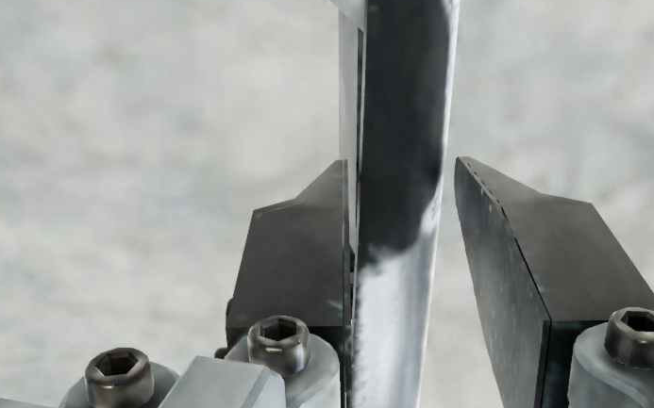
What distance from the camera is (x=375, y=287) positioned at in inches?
5.46

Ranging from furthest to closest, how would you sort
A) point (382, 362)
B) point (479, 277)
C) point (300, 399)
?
point (382, 362) > point (479, 277) > point (300, 399)

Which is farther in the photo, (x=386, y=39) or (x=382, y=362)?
(x=382, y=362)

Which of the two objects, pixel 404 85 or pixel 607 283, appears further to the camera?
pixel 404 85

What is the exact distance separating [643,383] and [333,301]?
29mm

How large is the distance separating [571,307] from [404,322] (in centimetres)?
7.4

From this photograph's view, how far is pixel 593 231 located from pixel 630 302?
1.5cm

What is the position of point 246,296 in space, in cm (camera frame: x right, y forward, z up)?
(-0.8, 7.8, -0.9)

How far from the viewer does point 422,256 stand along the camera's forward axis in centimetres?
13.8

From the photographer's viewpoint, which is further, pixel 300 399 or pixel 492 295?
pixel 492 295

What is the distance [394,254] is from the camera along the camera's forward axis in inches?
5.32

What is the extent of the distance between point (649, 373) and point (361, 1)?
0.064 metres

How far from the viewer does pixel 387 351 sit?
5.92 inches

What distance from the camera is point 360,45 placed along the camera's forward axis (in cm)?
12.2

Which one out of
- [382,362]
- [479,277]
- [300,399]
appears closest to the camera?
[300,399]

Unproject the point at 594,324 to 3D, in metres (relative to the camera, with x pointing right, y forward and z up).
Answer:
(0.025, 0.072, -0.011)

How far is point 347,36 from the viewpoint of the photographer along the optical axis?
0.127 meters

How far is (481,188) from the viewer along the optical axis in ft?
0.343

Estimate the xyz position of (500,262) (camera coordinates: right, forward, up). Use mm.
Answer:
(21, 92, -7)

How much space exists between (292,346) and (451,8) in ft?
0.216

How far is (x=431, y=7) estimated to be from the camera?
0.357 ft

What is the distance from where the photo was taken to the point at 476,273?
11.0cm
